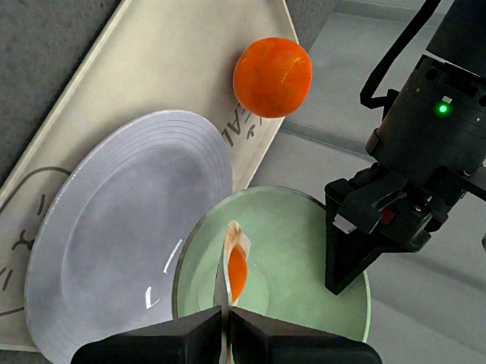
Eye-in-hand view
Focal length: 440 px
Prompt: The orange at <277, 73>: how far above or below the gripper axis, as the wrist camera sees it?
Response: Up by 11.2 cm

Prompt: how far in front of the tool tip is the orange at <277, 73>, along the approach
Response: 23.1 cm

Prompt: Need the left-right offset of the orange at <277, 73> wrt the fingertips.
Response: Right by 4.6 cm

